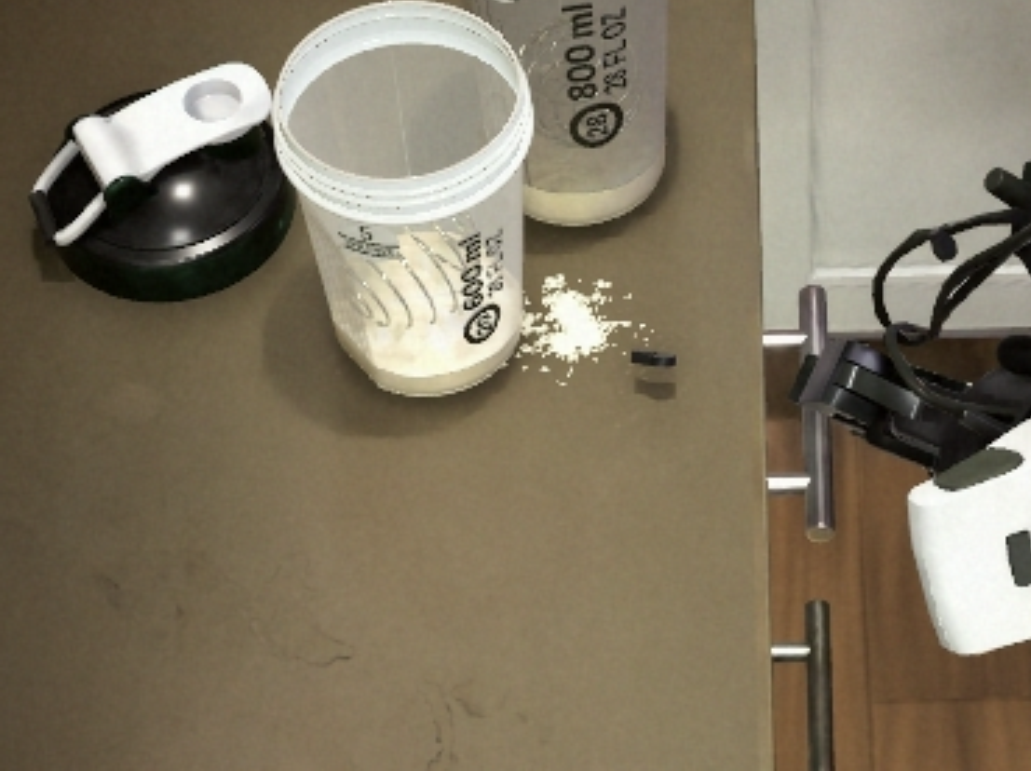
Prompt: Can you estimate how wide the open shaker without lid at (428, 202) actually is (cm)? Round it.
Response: The open shaker without lid at (428, 202) measures 8 centimetres across.

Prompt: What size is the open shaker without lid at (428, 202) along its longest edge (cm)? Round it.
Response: The actual length of the open shaker without lid at (428, 202) is close to 15 centimetres.

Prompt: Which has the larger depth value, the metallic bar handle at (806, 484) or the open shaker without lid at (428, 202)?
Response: Of the metallic bar handle at (806, 484) and the open shaker without lid at (428, 202), the one farther from the camera is the metallic bar handle.

